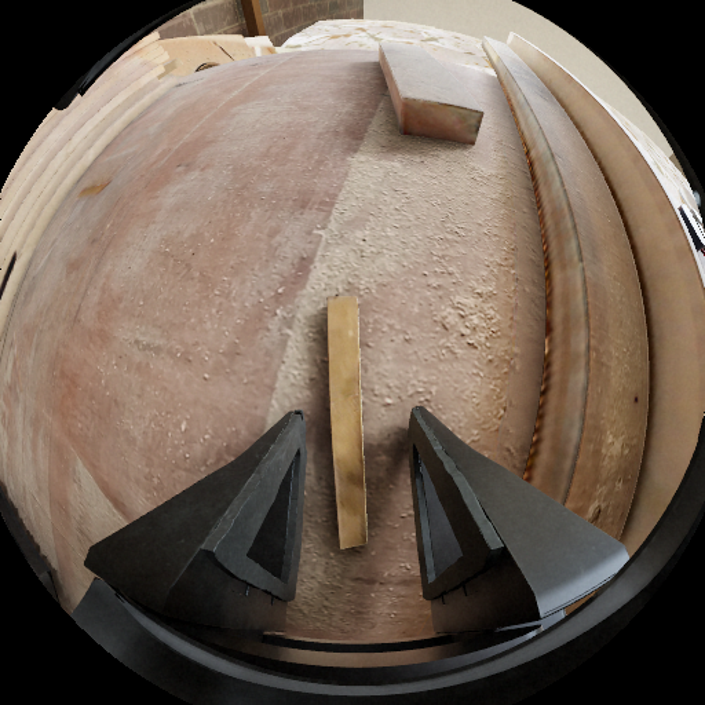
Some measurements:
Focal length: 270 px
Tell me the distance from the camera to the wooden block at [430, 98]. Use a full sentence. -> The estimated depth of the wooden block at [430, 98] from the camera is 11.0 cm.
Which is closer to where the photo was taken from, pixel [533, 187] or pixel [346, 409]? Use a full sentence. -> Comparing pixel [533, 187] with pixel [346, 409], the nearer to the camera is pixel [346, 409].
what depth is the short wooden stick at [349, 386] at
Use a full sentence. -> The image puts the short wooden stick at [349, 386] at a depth of 9.7 cm.
